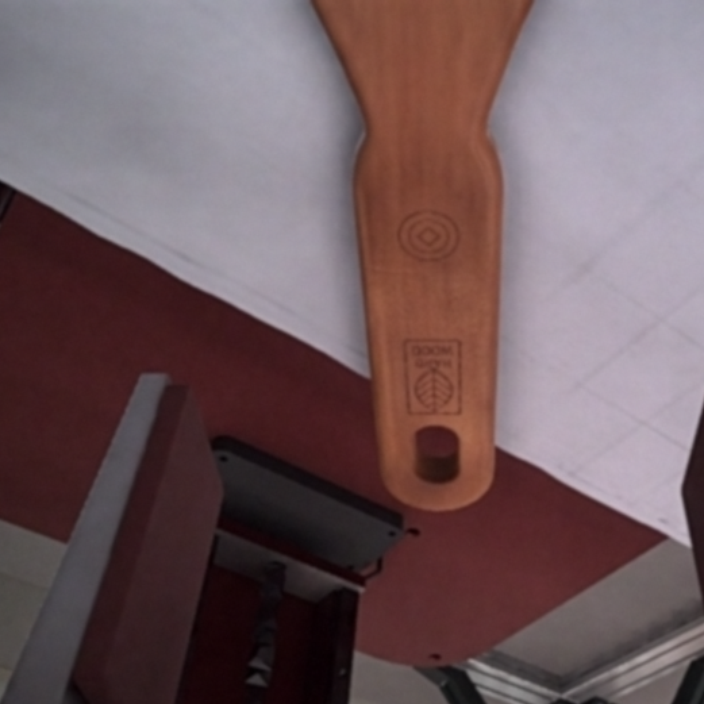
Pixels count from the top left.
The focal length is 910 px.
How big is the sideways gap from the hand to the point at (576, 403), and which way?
Right 25 millimeters.
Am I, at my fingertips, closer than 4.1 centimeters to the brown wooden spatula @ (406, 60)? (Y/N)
N.
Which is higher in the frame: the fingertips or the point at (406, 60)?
The point at (406, 60).
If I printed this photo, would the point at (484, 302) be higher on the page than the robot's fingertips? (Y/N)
Y.
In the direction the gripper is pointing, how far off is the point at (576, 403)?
50 millimeters.
